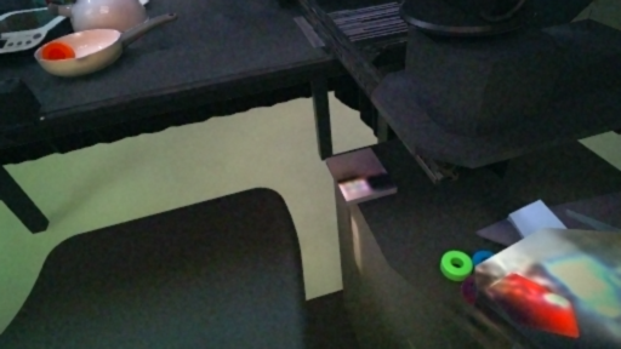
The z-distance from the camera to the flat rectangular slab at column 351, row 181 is 61.3 cm.
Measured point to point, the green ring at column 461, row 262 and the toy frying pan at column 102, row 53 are 55.8 cm apart.
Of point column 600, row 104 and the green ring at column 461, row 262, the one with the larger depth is the green ring at column 461, row 262.
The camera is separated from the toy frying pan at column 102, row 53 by 51.8 cm.
